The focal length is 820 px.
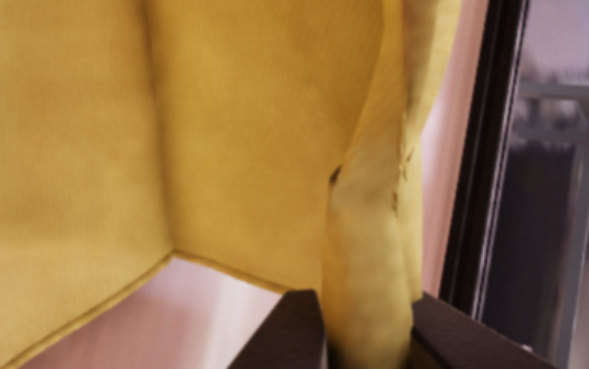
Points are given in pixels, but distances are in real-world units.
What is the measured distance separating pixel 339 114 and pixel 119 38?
60 mm

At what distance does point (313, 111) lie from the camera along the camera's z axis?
7.20 inches

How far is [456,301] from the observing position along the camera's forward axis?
447mm

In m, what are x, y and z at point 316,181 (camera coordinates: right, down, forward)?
(0.005, -0.001, 0.188)

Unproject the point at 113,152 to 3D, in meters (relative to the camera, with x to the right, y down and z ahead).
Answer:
(-0.044, -0.008, 0.201)

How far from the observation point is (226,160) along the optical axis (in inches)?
8.09

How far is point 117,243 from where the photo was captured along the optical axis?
8.14 inches

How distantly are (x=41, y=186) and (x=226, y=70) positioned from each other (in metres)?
0.050

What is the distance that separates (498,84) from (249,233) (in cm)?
28.6

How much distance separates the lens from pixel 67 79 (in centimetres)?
18.7

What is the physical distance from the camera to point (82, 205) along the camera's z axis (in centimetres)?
19.5

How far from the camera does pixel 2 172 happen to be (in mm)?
173

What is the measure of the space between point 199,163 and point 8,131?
0.173 ft

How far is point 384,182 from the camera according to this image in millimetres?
97

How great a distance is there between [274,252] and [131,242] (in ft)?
0.122

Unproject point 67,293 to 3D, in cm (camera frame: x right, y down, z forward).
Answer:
(-5.3, 2.5, 19.5)

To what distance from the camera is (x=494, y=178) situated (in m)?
0.448
